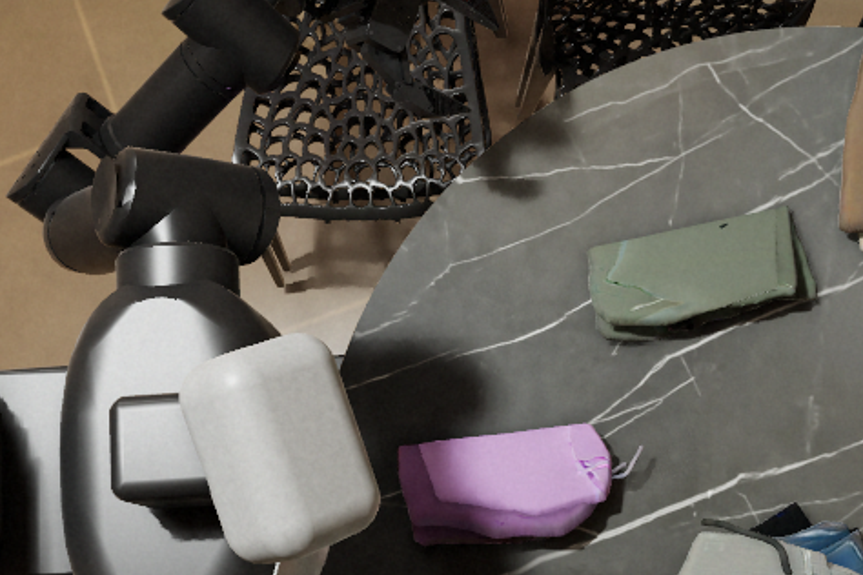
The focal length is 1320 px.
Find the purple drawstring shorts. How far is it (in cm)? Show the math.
Pixel: (510, 475)
Edges: (406, 500), (629, 474)
Apparent span = sqrt((629 - 406)^2 + (500 - 474)^2) = 225 px
Real span: about 26.9 cm
Depth = focal length * real span / apparent span = 1320 * 26.9 / 225 = 157.8 cm
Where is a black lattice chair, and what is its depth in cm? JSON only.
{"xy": [463, 40], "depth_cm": 203.6}
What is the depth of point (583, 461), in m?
1.58
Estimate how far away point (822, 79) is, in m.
1.67
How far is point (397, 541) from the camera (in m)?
1.63
